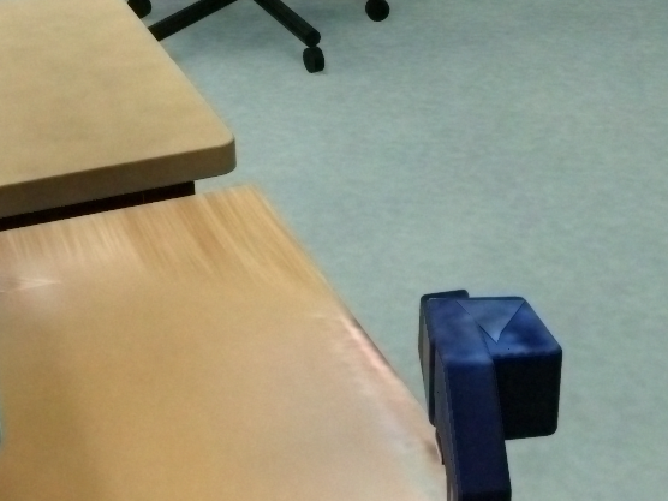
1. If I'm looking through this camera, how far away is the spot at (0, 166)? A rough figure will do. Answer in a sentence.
The depth is 79 centimeters.
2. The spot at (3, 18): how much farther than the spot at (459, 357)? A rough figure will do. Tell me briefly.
By about 63 centimeters.
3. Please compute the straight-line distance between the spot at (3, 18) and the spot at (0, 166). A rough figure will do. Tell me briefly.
About 29 centimeters, straight-line.
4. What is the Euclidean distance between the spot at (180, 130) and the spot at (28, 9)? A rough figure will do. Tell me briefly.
About 30 centimeters apart.
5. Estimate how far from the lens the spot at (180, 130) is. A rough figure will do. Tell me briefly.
83 centimeters or so.
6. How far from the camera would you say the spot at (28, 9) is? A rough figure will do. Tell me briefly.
Close to 106 centimeters.
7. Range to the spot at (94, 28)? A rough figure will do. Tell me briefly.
Roughly 101 centimeters.
